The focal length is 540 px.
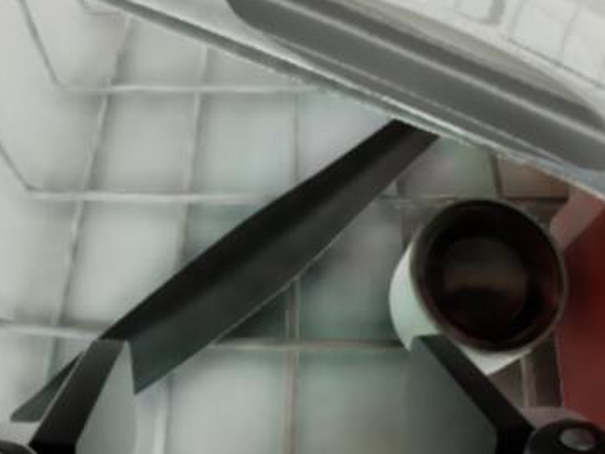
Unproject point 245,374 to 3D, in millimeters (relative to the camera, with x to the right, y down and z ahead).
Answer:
(-15, 41, 146)

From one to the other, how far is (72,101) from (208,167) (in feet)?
0.203

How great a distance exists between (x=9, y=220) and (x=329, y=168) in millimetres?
107

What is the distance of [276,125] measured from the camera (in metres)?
0.185

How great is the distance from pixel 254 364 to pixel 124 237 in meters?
0.057

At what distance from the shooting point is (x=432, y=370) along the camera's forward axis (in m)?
0.088

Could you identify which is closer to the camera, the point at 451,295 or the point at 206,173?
the point at 451,295

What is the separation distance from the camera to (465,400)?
0.074m

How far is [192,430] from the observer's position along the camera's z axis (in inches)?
5.44

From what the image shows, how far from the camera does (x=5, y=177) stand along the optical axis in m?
0.170

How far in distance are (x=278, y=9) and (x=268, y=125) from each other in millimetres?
145

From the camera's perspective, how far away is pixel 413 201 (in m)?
0.167

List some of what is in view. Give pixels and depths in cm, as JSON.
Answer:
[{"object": "black utensil", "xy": [208, 290], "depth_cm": 14.1}, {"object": "small cylinder", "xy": [467, 249], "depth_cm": 13.6}]

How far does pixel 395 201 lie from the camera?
166 mm

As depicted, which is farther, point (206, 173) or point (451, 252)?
point (206, 173)

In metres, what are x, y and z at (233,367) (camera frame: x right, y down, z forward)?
(-0.018, 0.039, 0.147)

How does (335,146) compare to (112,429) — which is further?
(335,146)

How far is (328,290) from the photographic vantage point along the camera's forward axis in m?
0.159
